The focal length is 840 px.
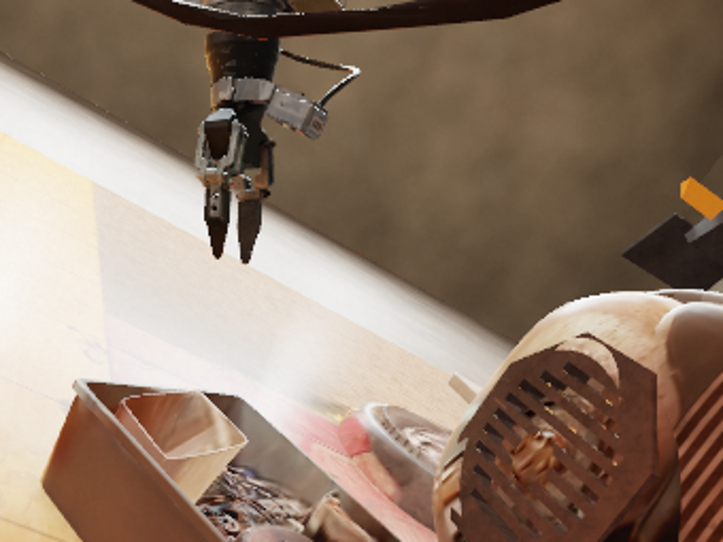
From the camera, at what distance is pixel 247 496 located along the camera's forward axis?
876 millimetres

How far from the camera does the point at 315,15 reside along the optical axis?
176 mm

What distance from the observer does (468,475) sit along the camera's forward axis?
643mm

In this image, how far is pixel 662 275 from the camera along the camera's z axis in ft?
3.036

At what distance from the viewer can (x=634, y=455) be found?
0.537 meters

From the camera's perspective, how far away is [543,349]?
64.9cm

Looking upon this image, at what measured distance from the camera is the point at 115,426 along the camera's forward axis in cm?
67.0

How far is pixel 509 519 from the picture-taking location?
58.9cm

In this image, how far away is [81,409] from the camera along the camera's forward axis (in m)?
0.703
